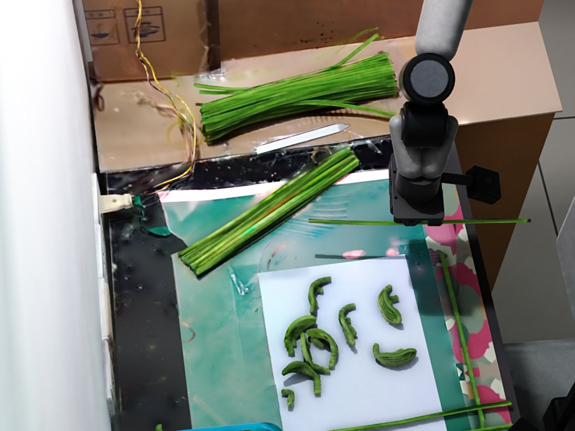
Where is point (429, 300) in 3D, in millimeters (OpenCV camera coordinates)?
(197, 118, 1719)

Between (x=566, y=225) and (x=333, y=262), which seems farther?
(x=333, y=262)

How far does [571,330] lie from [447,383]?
3.100 ft

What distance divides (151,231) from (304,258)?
0.721 feet

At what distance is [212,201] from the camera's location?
179.5 cm

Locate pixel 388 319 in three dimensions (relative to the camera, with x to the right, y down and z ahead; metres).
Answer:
(0.138, 0.142, 1.695)

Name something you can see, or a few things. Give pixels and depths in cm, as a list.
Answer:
- curved green vegetable [345,326]: 166.7 cm
- flat white strip [326,130]: 185.9 cm
- long green rod [336,221]: 170.3 cm

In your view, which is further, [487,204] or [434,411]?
[487,204]

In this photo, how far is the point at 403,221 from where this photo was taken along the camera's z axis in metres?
1.606

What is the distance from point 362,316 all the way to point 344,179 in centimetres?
22.6

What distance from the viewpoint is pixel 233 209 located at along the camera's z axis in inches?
70.42

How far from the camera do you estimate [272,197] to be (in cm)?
178.9

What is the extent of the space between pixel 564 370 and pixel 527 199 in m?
0.533

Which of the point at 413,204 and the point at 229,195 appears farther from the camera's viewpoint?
the point at 229,195

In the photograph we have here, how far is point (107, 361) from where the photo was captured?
160.5 centimetres

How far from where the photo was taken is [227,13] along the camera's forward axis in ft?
6.034

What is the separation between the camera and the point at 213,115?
182.0 cm

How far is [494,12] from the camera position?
1.944 metres
